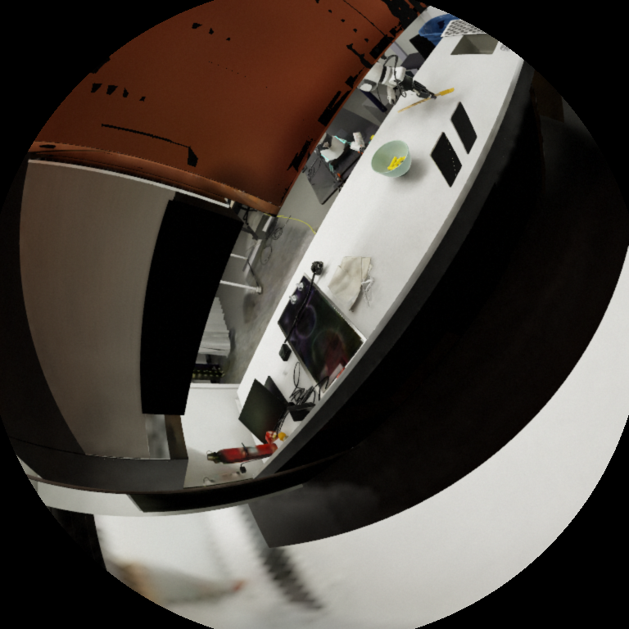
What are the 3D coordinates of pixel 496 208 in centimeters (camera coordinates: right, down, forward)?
(62.6, -36.4, 54.3)

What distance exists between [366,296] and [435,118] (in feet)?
2.661

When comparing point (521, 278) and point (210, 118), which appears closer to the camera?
point (210, 118)

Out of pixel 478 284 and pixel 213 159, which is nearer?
pixel 213 159

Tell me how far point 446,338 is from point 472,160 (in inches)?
38.25

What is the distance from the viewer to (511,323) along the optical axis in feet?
3.175

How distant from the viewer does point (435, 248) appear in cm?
49.4

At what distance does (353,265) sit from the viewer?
820 millimetres

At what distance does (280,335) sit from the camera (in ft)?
3.756

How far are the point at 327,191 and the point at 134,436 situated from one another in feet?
4.750

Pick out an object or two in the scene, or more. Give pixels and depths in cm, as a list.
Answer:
- mint green bowl [384,152]: 69.9 cm
- beige folded cloth [349,282]: 82.4 cm
- extinguisher [232,453]: 87.2 cm

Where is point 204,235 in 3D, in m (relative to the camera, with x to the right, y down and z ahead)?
(-0.140, -0.100, 0.253)

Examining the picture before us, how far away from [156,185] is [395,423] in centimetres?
174.7

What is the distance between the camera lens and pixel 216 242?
26.8cm

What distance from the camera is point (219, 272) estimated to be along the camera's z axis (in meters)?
0.295

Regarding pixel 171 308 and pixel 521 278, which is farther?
pixel 521 278

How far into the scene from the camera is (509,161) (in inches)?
17.95

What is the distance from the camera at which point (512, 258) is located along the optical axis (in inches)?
38.75
